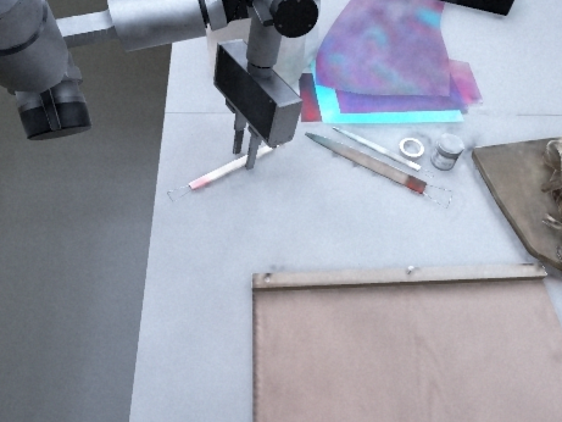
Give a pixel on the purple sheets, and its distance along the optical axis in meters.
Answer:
(380, 72), 0.924 meters

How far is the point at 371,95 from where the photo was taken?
2.929ft

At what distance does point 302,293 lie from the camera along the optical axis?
2.201ft

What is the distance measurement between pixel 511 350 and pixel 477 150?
357mm

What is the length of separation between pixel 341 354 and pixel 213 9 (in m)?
0.461

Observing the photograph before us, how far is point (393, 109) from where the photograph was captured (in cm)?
87.5

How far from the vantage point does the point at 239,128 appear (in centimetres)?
75.6

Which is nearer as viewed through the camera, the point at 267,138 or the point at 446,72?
the point at 267,138

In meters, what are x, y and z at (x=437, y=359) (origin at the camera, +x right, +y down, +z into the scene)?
(0.217, 0.201, 0.622)

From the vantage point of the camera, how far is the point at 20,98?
494mm

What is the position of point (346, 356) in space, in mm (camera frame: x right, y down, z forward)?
(92, 193, 624)

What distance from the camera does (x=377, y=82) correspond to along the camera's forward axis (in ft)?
2.980

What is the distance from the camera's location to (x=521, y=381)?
1.989ft

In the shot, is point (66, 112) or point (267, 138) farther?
point (267, 138)

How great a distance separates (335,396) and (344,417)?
0.084ft

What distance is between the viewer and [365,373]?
61.3 centimetres

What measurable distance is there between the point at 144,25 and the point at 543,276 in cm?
65.5

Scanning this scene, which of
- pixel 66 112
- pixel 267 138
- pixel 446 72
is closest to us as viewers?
pixel 66 112
